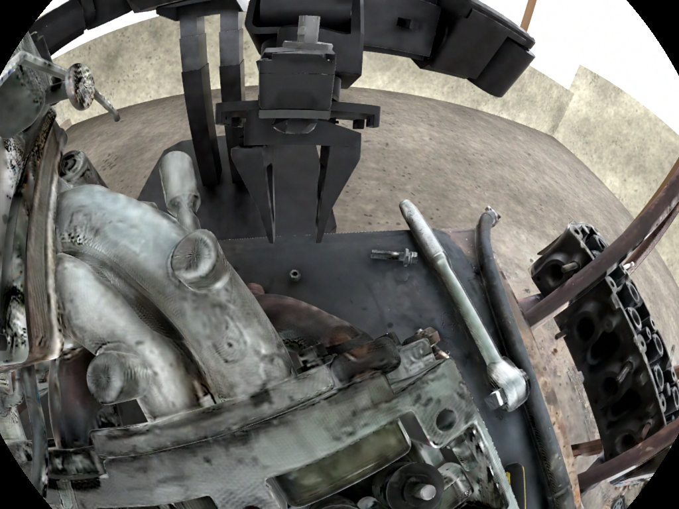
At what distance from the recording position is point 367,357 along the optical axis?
103 millimetres

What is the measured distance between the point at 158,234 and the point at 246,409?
75 mm

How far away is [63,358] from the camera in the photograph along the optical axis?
0.076 meters

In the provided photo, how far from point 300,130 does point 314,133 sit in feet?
0.195

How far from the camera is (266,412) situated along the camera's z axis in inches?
3.10

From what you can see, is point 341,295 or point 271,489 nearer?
point 271,489

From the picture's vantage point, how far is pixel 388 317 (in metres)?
0.224

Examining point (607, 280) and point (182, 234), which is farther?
point (607, 280)

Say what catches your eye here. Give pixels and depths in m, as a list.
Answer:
- silver ratchet handle [514,381]: 0.162 m
- black hose [513,335]: 0.202 m

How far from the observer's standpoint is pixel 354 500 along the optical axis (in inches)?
3.82

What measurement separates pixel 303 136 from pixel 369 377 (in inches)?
5.15

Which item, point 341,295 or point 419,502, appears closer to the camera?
point 419,502

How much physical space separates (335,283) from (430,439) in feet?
0.547

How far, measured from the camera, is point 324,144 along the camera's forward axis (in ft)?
0.478

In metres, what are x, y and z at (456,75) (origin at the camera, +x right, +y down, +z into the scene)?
(0.144, -0.221, 0.252)

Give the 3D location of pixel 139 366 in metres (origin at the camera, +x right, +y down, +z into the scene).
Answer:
(-0.071, 0.040, 0.070)

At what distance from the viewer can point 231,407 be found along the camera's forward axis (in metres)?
0.078

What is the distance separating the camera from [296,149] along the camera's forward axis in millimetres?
877
